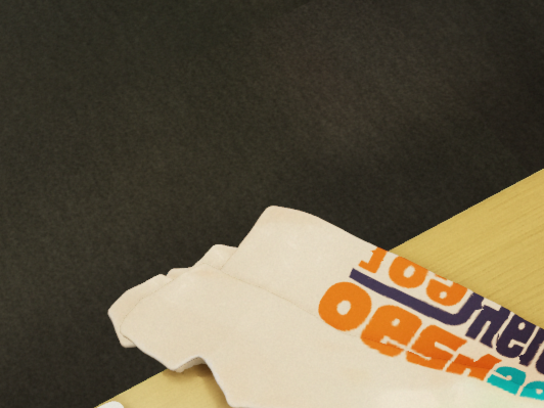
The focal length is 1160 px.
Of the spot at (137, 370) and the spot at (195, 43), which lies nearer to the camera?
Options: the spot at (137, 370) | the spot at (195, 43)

the spot at (137, 370)

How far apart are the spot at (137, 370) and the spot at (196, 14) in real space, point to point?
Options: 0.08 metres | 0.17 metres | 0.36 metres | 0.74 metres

0.74 metres

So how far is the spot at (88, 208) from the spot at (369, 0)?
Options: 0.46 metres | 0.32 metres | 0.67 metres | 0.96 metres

0.67 metres

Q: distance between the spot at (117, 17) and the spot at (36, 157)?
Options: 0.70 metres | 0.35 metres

0.35 metres

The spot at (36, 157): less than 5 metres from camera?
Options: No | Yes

Yes

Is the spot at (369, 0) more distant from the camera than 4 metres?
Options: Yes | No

No

